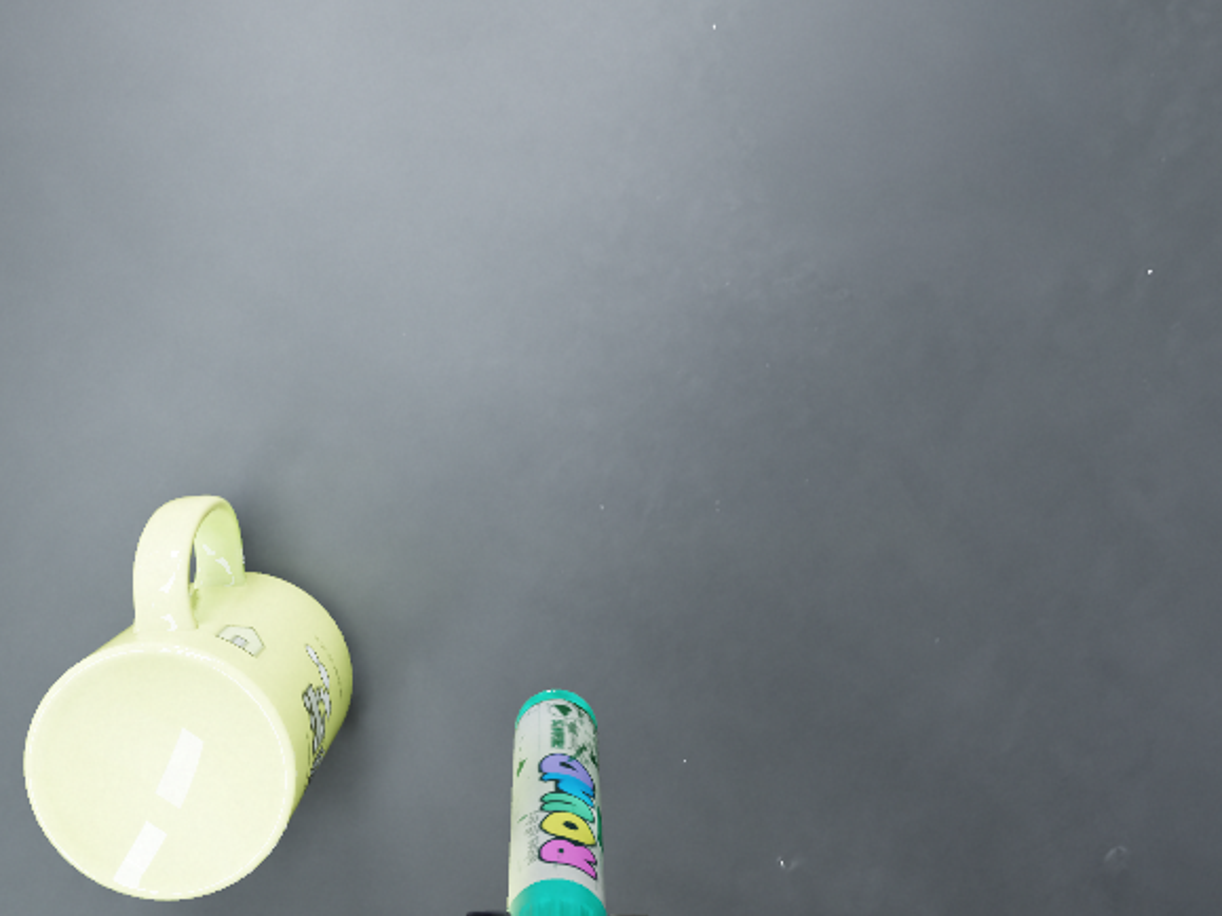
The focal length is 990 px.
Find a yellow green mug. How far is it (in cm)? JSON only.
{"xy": [247, 699], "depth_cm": 30.2}
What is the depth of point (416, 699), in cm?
40.0
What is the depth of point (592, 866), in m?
0.171
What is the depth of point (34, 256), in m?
0.375
